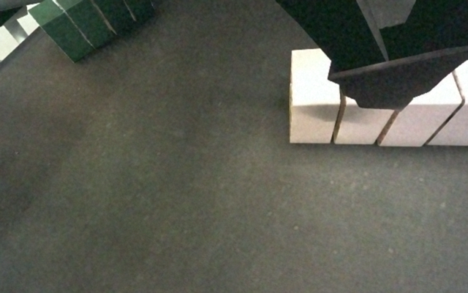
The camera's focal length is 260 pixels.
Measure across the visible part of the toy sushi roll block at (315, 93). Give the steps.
Physical size ~ 4.9 cm
Endpoints: (315, 49), (315, 143)
Apparent size = 143 - 49 = 94 px
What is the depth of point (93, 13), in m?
0.21
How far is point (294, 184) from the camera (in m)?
0.14
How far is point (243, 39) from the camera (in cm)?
20.1
